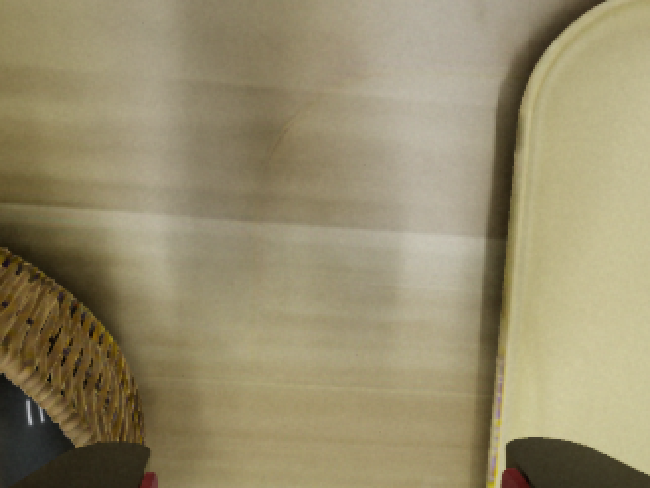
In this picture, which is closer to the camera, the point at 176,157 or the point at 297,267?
the point at 176,157

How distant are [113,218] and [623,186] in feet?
0.731

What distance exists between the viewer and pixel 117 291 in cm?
26.3

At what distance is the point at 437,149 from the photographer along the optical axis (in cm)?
25.1

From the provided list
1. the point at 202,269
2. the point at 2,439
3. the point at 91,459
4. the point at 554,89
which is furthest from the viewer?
the point at 202,269

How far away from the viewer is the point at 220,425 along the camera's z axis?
11.61 inches

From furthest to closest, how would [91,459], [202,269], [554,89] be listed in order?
[202,269] > [554,89] > [91,459]

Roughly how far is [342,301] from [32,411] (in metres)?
0.138

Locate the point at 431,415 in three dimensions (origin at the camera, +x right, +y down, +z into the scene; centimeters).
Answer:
(5.4, 8.8, 30.3)

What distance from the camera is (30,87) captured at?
227 millimetres

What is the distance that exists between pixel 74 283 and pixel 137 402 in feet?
0.205

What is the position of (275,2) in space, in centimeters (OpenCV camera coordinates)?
(-1.9, -9.4, 22.4)

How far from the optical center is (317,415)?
29.7cm

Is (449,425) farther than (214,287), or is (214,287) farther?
(449,425)

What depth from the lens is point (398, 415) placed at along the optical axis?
0.988 ft

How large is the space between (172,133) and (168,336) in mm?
97

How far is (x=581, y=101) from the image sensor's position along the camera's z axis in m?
0.245

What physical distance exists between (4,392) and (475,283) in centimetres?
20.5

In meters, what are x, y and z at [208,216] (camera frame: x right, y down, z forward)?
(-0.051, -0.012, 0.253)

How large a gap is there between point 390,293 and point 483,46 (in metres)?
0.114

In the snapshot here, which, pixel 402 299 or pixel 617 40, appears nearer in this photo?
pixel 617 40

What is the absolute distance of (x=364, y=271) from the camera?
10.61 inches

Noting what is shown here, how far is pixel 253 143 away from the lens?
0.243 metres
